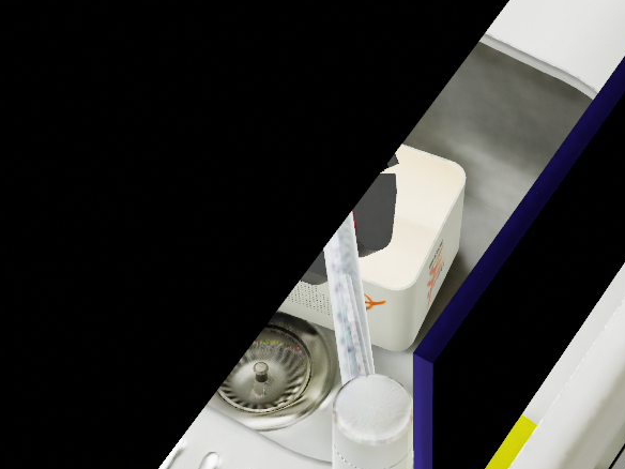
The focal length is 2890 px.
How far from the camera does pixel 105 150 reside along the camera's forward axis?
93.7cm

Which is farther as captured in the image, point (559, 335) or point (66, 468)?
point (559, 335)

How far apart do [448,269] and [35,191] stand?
134.7 cm

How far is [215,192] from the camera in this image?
1039mm

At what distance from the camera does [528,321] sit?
159.3 centimetres

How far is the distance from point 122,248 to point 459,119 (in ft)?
4.293

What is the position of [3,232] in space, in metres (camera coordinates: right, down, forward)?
(-0.096, 0.000, 0.897)

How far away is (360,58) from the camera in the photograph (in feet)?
3.635

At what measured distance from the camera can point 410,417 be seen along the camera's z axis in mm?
1788

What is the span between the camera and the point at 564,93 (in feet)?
7.168

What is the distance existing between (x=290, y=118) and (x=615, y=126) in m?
0.527

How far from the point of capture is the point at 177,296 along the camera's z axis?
41.41 inches

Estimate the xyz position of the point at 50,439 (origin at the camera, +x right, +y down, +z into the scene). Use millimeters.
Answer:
(-91, 72, 1008)

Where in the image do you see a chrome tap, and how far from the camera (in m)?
[353, 323], 1.817 m

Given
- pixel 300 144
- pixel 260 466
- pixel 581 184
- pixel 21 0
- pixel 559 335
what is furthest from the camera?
pixel 260 466

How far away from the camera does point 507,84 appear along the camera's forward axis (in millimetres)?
2216

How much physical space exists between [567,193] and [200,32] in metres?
0.609

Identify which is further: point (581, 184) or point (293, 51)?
point (581, 184)
